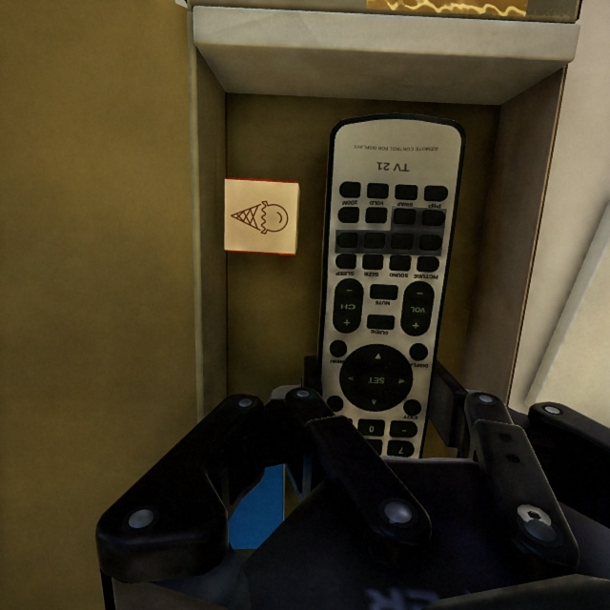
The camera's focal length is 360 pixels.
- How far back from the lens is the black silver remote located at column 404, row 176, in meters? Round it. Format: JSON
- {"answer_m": 0.13}
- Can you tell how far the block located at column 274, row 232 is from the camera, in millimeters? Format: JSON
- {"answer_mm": 137}
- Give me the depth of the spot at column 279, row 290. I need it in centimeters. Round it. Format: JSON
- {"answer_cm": 17}
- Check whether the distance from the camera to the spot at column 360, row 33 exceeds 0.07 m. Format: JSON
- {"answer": true}
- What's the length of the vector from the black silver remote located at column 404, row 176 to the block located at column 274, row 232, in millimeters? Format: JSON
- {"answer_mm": 52}
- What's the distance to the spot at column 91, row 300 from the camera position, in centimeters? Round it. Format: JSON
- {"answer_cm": 10}
